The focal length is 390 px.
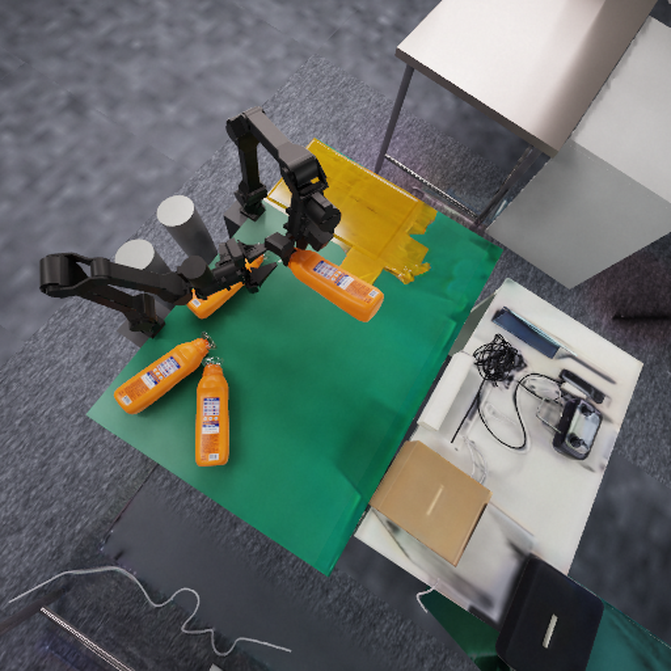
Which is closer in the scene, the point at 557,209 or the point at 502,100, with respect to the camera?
the point at 502,100

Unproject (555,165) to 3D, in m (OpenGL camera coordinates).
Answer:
(0.975, 0.754, -1.726)

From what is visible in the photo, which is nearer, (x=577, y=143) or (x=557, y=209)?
(x=577, y=143)

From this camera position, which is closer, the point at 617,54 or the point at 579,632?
the point at 579,632

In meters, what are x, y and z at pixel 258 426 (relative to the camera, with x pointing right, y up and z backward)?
(-0.222, -0.263, -1.123)

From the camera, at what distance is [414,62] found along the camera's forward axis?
1.587 meters

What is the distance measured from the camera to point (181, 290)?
3.097 feet

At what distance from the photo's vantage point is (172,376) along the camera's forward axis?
1.075 m

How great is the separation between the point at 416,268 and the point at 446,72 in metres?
0.886

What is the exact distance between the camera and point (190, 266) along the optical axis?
880 mm

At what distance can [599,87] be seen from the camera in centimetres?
165.3

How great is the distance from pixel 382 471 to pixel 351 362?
1.087ft

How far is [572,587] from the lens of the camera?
1060 millimetres

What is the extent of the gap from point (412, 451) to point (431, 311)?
47.7 cm

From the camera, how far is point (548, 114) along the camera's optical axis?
1574mm

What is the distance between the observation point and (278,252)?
0.884m

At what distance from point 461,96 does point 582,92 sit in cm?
52.7
